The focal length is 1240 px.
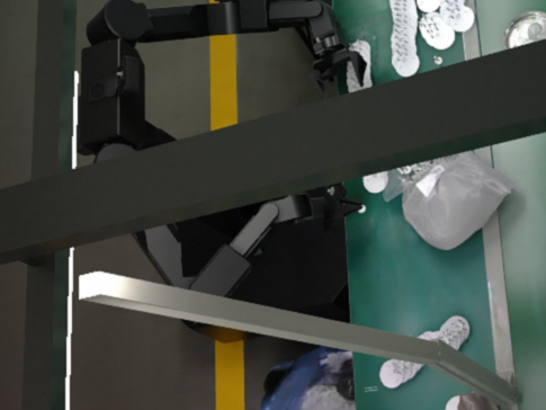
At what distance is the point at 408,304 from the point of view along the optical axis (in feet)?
9.700

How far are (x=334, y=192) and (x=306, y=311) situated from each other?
86.1 cm

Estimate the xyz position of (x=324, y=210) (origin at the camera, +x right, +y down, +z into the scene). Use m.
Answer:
(0.124, 0.012, 2.967)

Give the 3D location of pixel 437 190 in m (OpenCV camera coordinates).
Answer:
(0.376, -0.032, 2.829)

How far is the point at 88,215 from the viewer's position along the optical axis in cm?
153.6

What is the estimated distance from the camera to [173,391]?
13.354 ft

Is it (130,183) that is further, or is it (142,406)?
(142,406)

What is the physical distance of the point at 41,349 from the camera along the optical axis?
170.0cm

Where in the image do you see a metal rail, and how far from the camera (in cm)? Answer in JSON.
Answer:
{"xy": [494, 244], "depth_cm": 289.8}

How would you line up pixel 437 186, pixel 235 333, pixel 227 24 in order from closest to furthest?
pixel 437 186 < pixel 227 24 < pixel 235 333

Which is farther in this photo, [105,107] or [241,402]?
[241,402]

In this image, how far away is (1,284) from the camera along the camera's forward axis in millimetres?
4561

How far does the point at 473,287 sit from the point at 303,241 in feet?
3.051

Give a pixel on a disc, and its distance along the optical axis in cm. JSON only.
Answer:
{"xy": [467, 24], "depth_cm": 311.0}

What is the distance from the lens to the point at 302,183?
56.02 inches

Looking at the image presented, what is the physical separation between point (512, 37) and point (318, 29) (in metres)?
0.493

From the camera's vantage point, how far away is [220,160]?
1.468m

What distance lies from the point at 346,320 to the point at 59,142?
2.121m

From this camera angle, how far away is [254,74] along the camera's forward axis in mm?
4319
